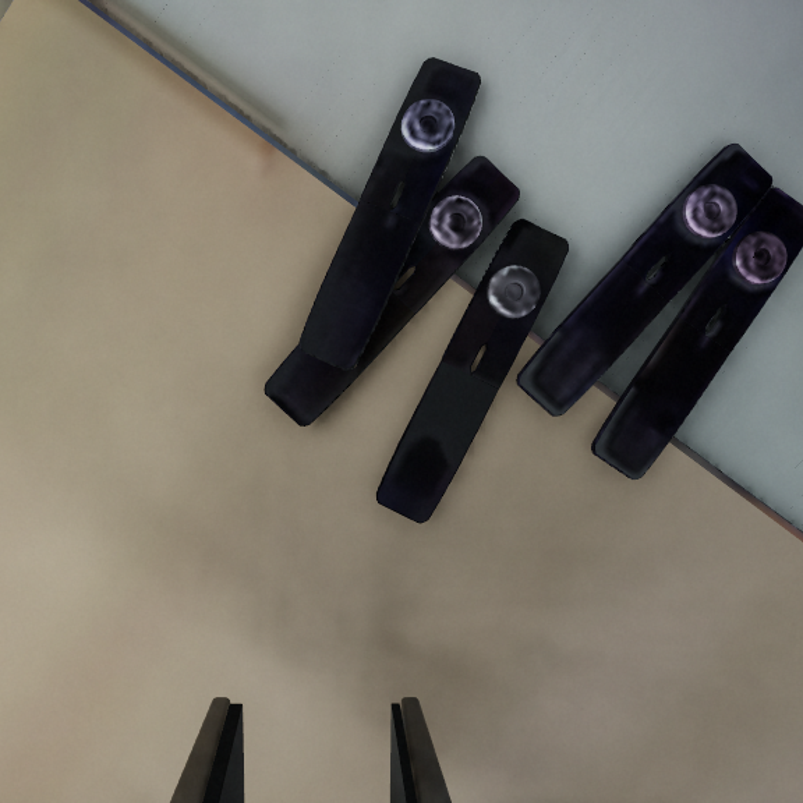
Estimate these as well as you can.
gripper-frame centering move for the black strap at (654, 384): right by 0.098 m, then up by 0.084 m
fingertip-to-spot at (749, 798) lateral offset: right by 0.136 m
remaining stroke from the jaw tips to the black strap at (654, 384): 0.047 m
